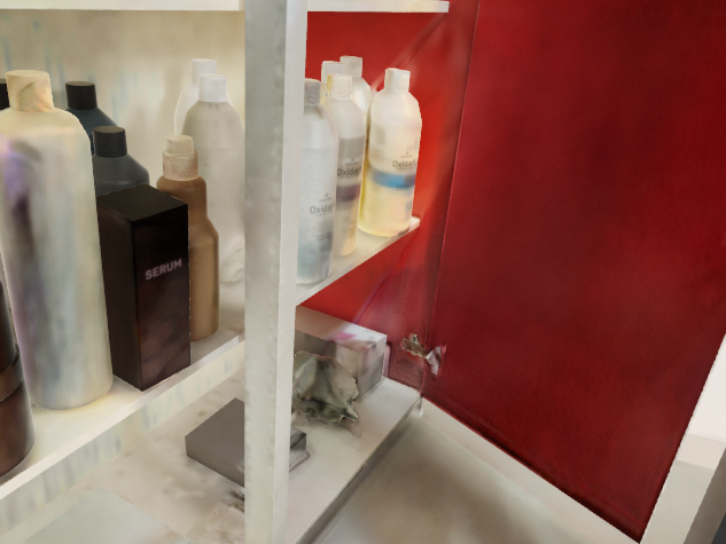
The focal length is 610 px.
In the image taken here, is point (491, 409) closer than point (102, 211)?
No

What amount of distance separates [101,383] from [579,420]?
0.705 metres

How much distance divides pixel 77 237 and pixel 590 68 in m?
0.656

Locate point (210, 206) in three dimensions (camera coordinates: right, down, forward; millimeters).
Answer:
(-189, -81, 771)

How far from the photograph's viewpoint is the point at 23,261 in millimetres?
509

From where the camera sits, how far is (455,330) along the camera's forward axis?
110.8cm

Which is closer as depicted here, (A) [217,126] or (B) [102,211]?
(B) [102,211]

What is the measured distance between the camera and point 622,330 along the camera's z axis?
86.4 centimetres

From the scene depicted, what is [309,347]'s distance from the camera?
3.954ft

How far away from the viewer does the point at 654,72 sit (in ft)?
2.448

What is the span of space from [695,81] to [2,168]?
724 mm

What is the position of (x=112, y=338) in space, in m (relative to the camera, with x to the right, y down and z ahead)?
(-0.244, 0.065, 0.611)

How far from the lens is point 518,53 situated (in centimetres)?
87.7

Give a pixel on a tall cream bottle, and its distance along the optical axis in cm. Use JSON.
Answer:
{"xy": [32, 158], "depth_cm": 47.3}

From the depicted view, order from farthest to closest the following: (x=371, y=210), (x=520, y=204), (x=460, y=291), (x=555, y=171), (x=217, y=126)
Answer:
1. (x=460, y=291)
2. (x=371, y=210)
3. (x=520, y=204)
4. (x=555, y=171)
5. (x=217, y=126)

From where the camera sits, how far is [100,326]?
57.2 centimetres

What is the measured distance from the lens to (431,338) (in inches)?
45.68

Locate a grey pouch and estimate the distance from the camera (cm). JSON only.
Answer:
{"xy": [327, 392], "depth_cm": 108.4}

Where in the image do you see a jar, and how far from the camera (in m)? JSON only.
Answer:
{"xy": [2, 444], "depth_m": 0.494}

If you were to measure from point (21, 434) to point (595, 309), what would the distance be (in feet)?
2.389
